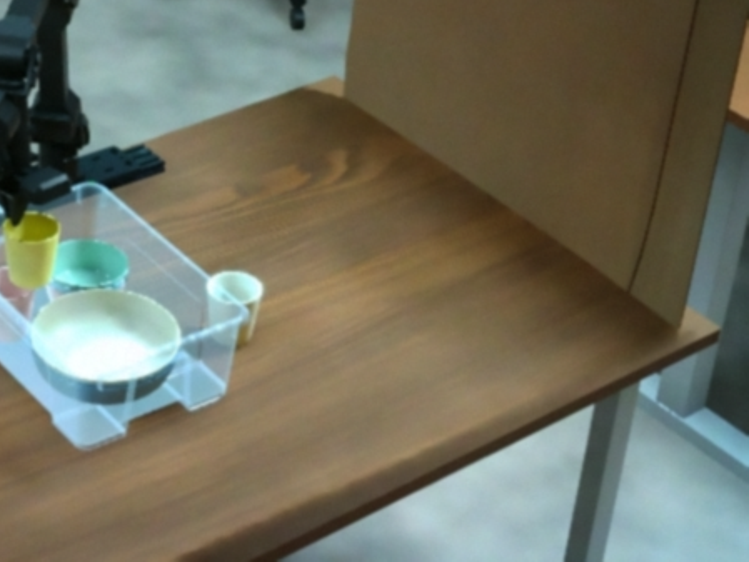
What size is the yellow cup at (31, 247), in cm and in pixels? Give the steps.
True size ≈ 10.4 cm
Endpoints: (31, 211), (31, 288)
Size in the image = 288 − 211 = 77 px
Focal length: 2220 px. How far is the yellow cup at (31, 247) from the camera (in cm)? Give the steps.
Depth = focal length × true size ÷ size in the image = 2220 × 10.4 ÷ 77 = 299.8 cm
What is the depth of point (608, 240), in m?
3.280
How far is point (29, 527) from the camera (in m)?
2.752
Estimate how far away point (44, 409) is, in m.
2.952
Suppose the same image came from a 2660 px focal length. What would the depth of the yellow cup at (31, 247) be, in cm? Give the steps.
Depth = focal length × true size ÷ size in the image = 2660 × 10.4 ÷ 77 = 359.3 cm
